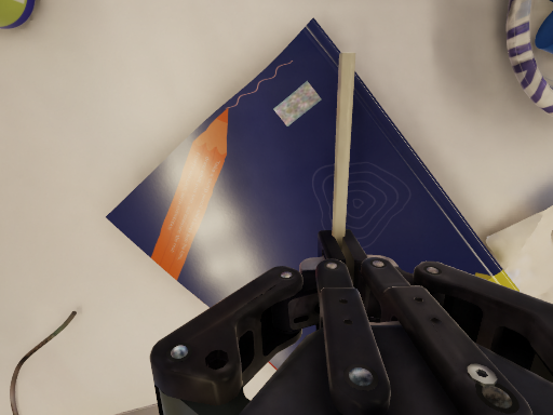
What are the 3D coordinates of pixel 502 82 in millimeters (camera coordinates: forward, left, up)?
(230, -165, 91)

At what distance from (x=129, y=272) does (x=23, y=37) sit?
19.2 cm

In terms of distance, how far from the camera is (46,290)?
0.284 meters

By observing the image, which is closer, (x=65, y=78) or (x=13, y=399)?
(x=65, y=78)

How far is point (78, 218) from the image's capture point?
263 millimetres

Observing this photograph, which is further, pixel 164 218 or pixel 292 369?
pixel 164 218

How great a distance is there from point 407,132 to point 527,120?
90 millimetres

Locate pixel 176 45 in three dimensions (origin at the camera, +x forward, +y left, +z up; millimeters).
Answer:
(223, 71, 114)

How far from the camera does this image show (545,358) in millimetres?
84

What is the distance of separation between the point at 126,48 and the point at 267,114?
0.117 metres

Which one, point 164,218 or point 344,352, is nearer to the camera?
point 344,352

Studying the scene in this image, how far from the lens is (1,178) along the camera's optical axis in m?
0.252

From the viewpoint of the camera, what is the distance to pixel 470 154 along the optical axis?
9.68 inches

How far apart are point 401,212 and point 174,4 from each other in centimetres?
21.0

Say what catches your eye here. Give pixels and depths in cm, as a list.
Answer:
- wooden stick (348,88): 13.1 cm

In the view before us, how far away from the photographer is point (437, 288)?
0.110 metres

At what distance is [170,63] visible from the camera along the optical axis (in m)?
0.226

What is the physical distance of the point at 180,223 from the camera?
21.7 cm
